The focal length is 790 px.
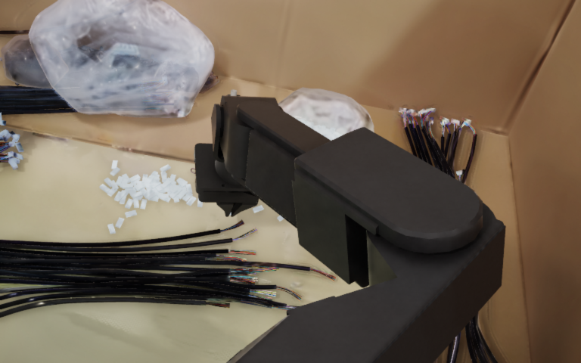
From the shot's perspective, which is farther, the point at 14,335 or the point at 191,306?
the point at 191,306

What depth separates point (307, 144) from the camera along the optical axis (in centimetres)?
72.5

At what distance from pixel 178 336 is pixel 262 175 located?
268 millimetres

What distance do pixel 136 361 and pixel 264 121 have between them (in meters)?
0.328

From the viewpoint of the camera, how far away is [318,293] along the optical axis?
98.7 cm

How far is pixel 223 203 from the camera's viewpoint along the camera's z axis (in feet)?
3.055

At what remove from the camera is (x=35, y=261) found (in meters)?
0.941

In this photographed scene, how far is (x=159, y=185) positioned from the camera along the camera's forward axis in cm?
104.6

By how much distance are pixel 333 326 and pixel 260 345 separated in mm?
50

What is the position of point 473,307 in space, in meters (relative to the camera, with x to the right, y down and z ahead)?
(0.141, 0.097, 0.605)

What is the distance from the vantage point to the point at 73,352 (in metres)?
0.889

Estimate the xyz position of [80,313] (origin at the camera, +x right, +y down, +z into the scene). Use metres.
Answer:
(-0.245, 0.154, 0.920)

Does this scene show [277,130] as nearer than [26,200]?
Yes

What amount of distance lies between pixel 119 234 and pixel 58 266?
86 mm

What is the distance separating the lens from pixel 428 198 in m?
0.602

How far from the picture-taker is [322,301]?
548mm

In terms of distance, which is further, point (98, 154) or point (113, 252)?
point (98, 154)

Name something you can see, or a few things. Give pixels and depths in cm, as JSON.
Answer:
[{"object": "plastic bag", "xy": [155, 60], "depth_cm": 105.3}, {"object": "cable", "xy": [174, 237], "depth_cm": 99.8}]
